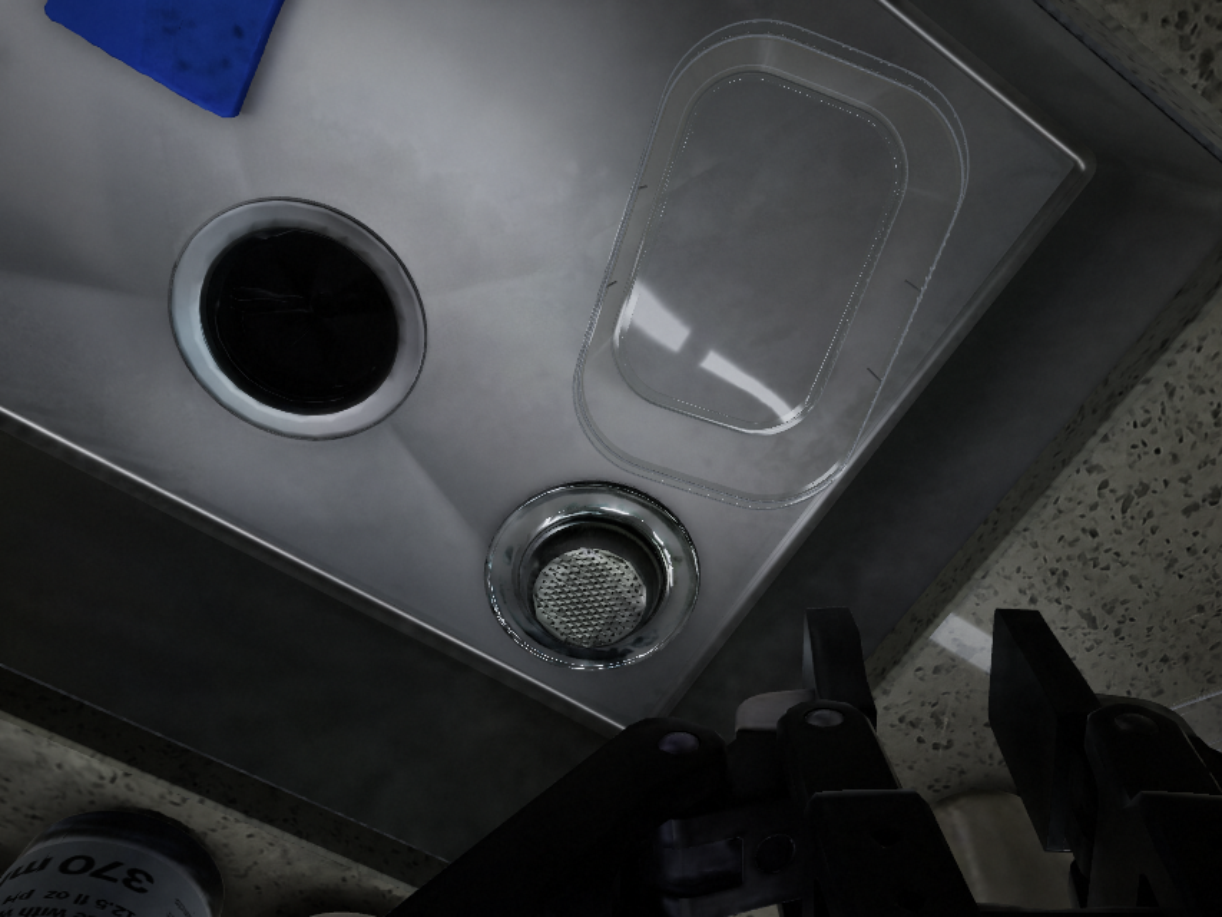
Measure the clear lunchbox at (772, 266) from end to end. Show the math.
Physical span ≈ 19.6 cm
Endpoints: (696, 495), (846, 44)
Span in pixels = sqrt((846 - 696)^2 + (495 - 44)^2) = 475 px
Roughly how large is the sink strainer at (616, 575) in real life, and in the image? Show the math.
Physical span ≈ 11.3 cm
Endpoints: (484, 575), (700, 575)
Span in pixels = 700 - 484 = 216 px
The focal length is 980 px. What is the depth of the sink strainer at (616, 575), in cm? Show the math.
Distance from the camera = focal length * physical span / span in pixels = 980 * 11.3 / 216 = 51.3 cm
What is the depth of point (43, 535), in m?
0.42
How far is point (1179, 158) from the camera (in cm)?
35.3
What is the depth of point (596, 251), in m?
0.46
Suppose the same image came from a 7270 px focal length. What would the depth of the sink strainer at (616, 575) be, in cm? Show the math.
Distance from the camera = focal length * physical span / span in pixels = 7270 * 11.3 / 216 = 380.3 cm
